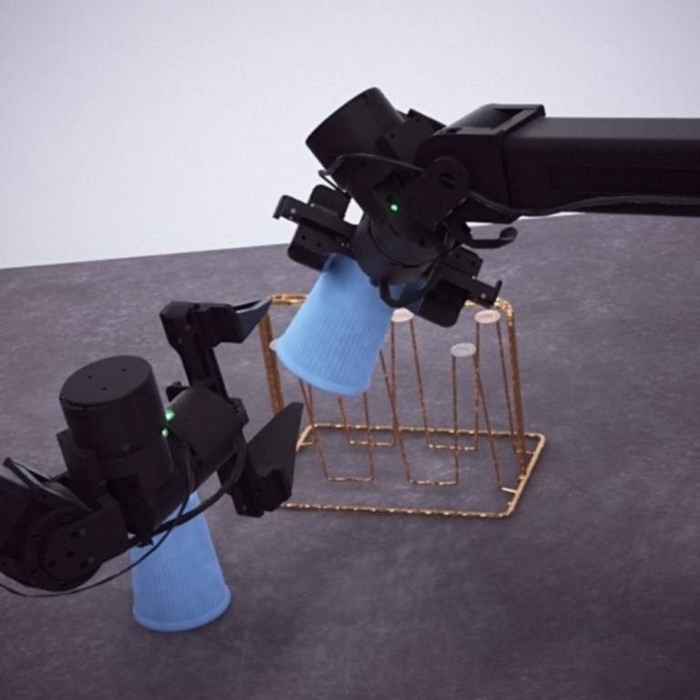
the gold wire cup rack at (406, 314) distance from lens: 1.70m.
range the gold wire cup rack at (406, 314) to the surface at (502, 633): 0.33m.
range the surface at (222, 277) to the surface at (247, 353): 0.21m.
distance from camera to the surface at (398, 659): 1.47m.
